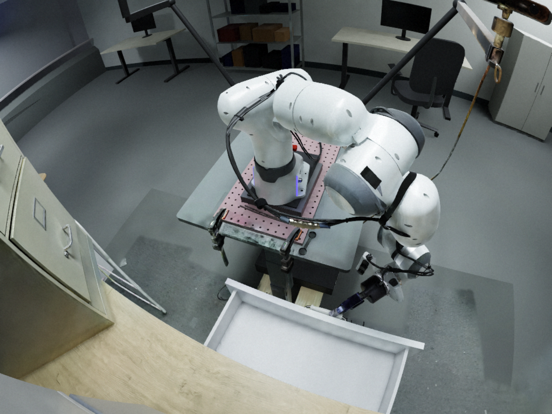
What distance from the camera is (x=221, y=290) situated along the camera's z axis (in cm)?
167.0

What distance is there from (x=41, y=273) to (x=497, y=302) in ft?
7.55

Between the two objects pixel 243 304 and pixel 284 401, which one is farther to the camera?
pixel 243 304

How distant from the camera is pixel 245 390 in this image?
560 mm

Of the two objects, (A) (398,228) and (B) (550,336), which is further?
(B) (550,336)

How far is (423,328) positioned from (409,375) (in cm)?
30.6

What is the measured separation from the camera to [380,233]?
75.1cm

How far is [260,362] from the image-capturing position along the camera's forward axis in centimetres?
72.8

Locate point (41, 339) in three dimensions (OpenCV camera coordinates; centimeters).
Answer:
(-65.8, 37.2, 51.1)

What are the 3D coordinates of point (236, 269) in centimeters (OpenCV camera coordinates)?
(-26.0, 41.2, 176.3)

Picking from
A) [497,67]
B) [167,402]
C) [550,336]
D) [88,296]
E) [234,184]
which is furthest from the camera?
[550,336]

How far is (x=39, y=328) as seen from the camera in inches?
19.23

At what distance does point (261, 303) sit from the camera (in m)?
0.80

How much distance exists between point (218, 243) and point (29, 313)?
1.990ft

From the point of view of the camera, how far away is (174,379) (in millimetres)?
578

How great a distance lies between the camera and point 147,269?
1.79 metres

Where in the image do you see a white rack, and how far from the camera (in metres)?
(102,252), 1.025 metres

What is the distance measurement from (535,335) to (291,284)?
187.5 cm
